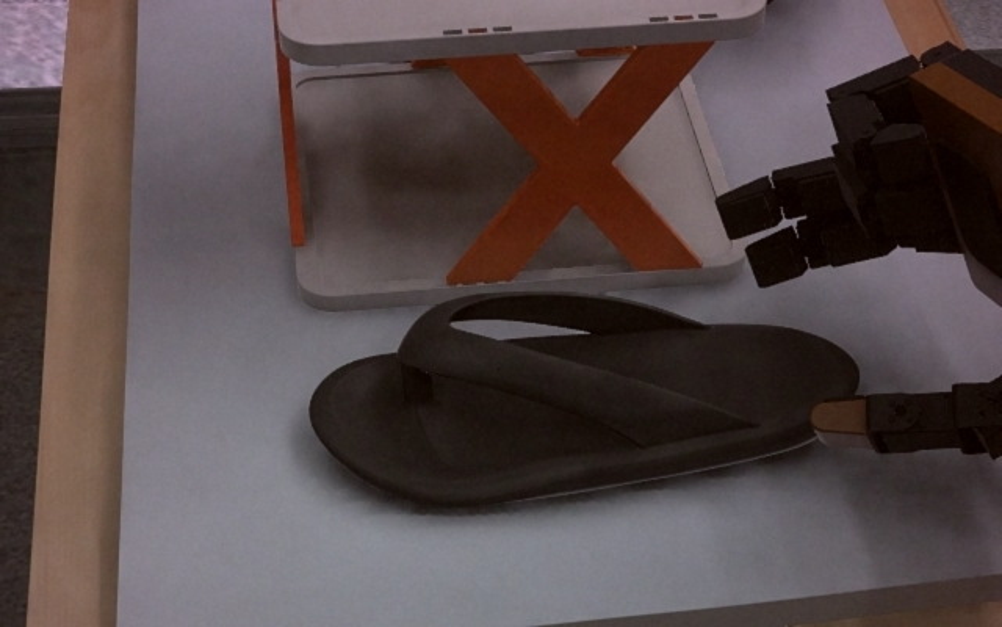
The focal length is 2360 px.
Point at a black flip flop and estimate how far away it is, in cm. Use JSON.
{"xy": [594, 389], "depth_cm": 119.4}
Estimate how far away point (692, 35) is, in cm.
124.5
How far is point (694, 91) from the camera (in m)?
1.485
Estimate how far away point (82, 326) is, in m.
1.350
